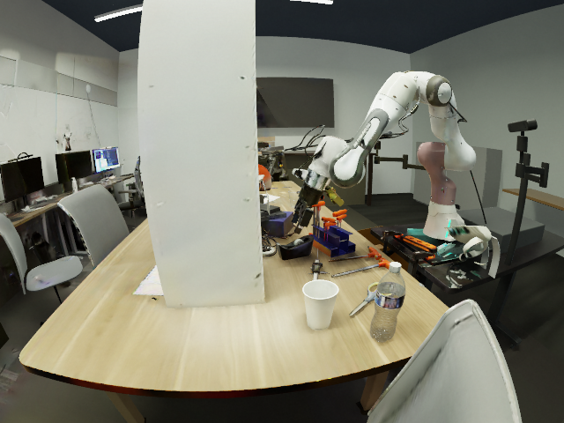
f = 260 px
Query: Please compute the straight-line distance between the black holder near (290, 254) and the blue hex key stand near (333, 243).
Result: 18.6 cm.
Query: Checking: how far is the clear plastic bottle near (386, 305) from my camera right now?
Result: 50.4 cm.
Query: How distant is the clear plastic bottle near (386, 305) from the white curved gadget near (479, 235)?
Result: 46.3 cm.
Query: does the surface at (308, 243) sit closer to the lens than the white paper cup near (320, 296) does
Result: No.
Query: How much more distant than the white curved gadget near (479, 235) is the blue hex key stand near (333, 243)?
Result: 37.1 cm.
